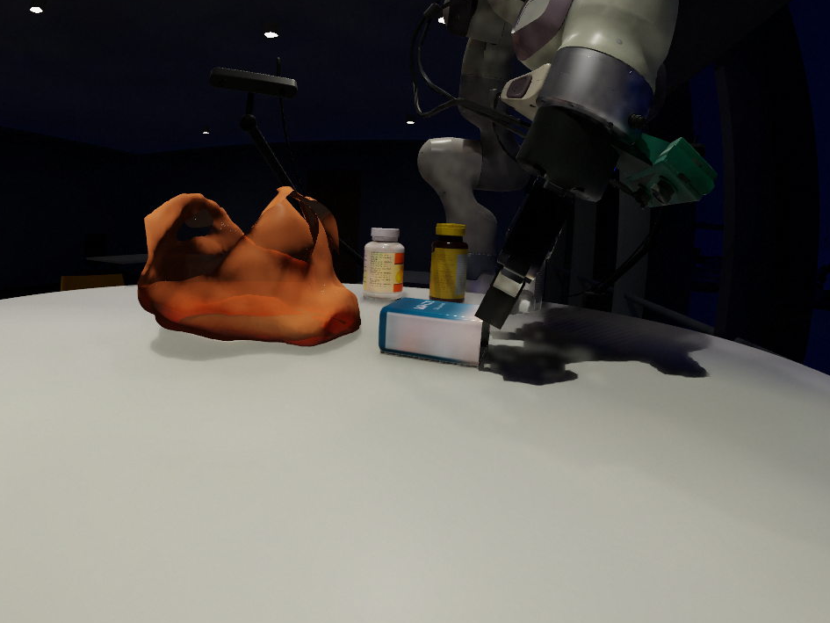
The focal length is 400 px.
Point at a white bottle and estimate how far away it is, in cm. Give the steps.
Location: (388, 264)
Opposite edges: (382, 299), (384, 240)
Size in the image = sqrt((384 - 382)^2 + (299 - 240)^2) = 59 px
True size ≈ 7.9 cm
Depth = focal length * true size / size in the image = 400 * 7.9 / 59 = 53.6 cm
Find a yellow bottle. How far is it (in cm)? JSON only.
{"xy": [443, 283], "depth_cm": 52.3}
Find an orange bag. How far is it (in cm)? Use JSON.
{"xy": [210, 269], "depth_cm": 42.2}
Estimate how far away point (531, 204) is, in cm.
23.3
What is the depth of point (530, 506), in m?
0.13
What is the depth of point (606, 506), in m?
0.12
